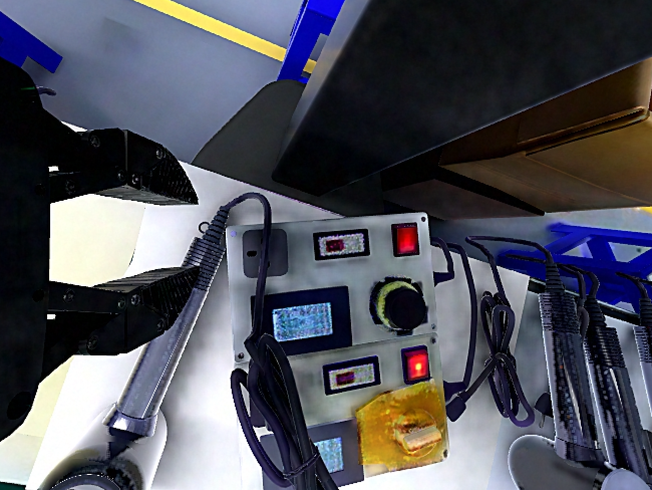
How far is the black power cord at [272, 365] from the fingertips, broken down into sideways, up-down and forward-back? I need it in mm. Answer: 59 millimetres to the right, then 84 millimetres down, then 9 millimetres forward
In this wrist-cam shot, should you move up or down to point straight at the black cord at [263, 277]? Answer: down
Is the black cord at [263, 277] to the gripper's left or to its right? Answer: right
How would the gripper need to translate, in its own coordinates, for its tips to touch the spot at pixel [343, 58]? I need it in mm. Answer: 109 millimetres to the right, then 139 millimetres up, then 44 millimetres forward
